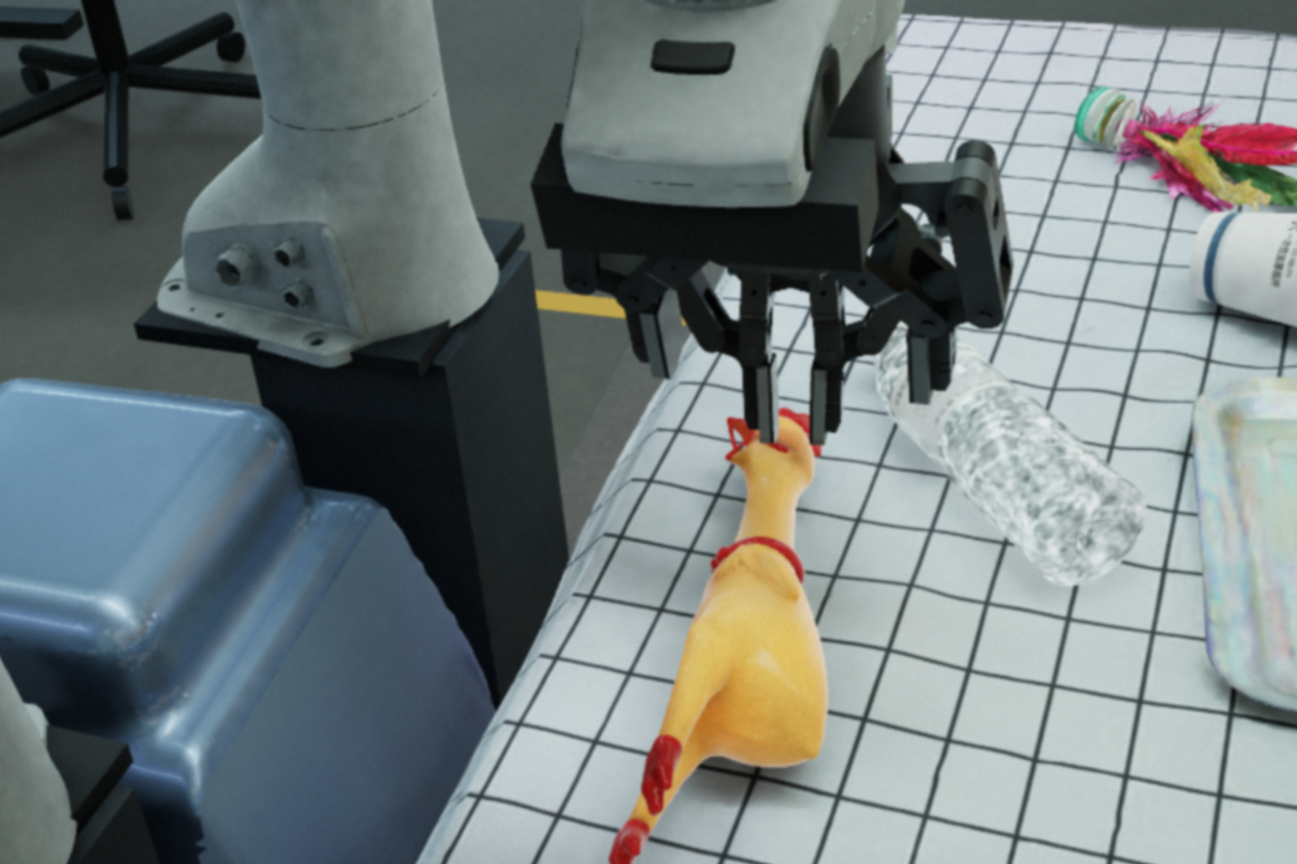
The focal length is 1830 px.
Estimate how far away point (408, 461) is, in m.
1.177
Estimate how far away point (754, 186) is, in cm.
46.7
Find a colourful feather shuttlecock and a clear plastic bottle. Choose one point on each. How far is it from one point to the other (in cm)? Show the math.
Colourful feather shuttlecock: at (1261, 142), depth: about 114.4 cm
Clear plastic bottle: at (969, 424), depth: about 92.0 cm
Offset in the image plane: about 29.8 cm
Depth offset = 114.4 - 92.0 = 22.4 cm
Straight-line distance = sqrt(offset in the image plane^2 + depth offset^2) = sqrt(29.8^2 + 22.4^2) = 37.3 cm
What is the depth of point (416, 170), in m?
1.091
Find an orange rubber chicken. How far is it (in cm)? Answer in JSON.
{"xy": [771, 632], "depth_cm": 79.1}
